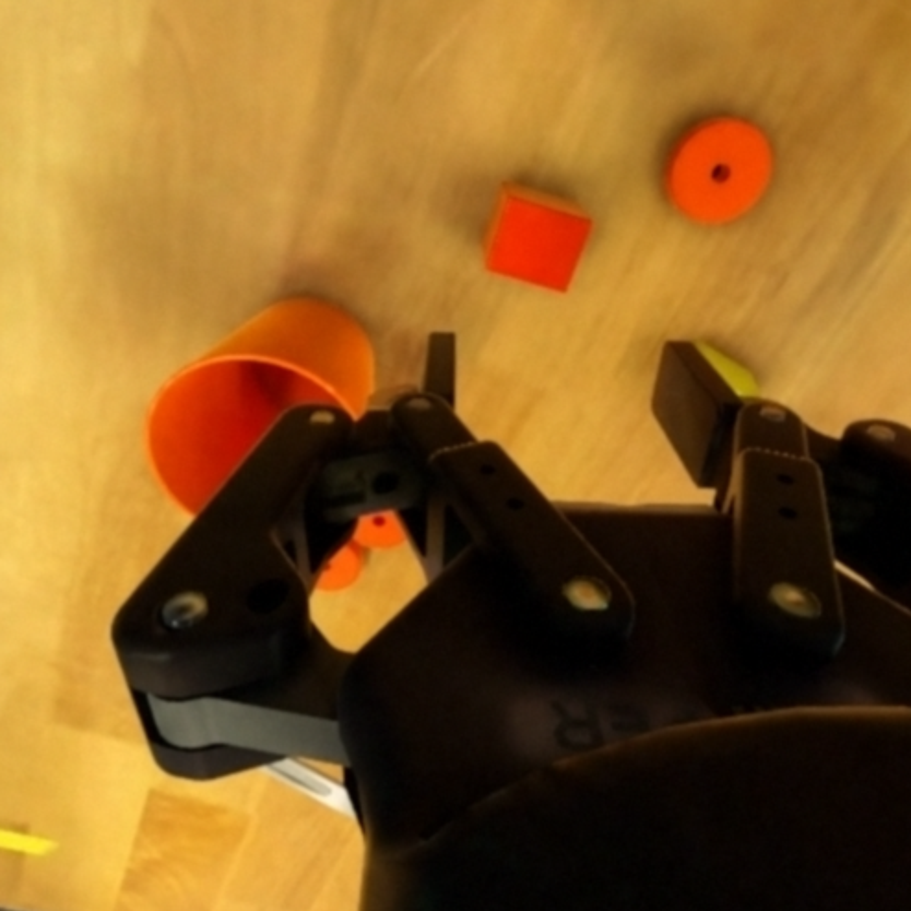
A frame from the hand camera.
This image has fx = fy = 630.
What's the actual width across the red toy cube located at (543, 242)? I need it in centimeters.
It measures about 4 centimeters.
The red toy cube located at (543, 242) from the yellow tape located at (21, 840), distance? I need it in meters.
I get 0.60 meters.
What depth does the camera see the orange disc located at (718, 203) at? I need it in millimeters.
About 242 millimeters from the camera.
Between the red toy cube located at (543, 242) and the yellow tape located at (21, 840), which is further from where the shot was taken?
The yellow tape is more distant.
